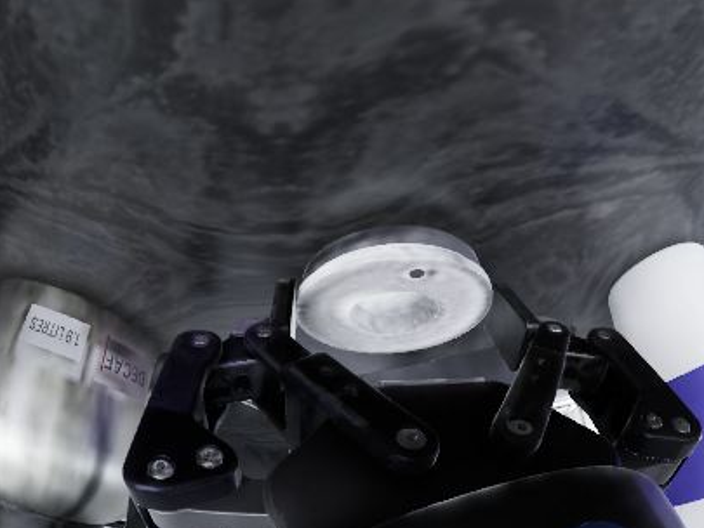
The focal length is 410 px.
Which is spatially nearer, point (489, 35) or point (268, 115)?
point (489, 35)

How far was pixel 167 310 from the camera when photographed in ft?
0.670

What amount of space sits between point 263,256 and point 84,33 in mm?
108

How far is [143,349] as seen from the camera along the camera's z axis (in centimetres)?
21.7

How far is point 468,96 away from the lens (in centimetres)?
10.5

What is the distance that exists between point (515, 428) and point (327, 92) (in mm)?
95

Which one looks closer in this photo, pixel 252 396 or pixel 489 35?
pixel 489 35

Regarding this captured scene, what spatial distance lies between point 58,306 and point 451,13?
8.73 inches

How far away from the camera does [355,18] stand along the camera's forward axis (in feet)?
0.283

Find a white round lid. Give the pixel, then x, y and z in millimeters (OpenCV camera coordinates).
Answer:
(402, 306), at (22, 19, 181)

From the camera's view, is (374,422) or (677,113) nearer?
(374,422)

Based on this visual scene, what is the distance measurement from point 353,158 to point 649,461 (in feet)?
0.405

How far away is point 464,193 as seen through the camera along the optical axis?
5.41 inches

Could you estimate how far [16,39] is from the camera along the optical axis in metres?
0.076

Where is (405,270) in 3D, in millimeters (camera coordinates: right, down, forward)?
(18, 2, 138)

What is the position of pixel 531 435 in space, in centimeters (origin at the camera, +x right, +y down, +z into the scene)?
(3.8, 3.7, 7.7)

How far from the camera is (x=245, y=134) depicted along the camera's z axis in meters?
0.114

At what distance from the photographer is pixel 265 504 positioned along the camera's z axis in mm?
71
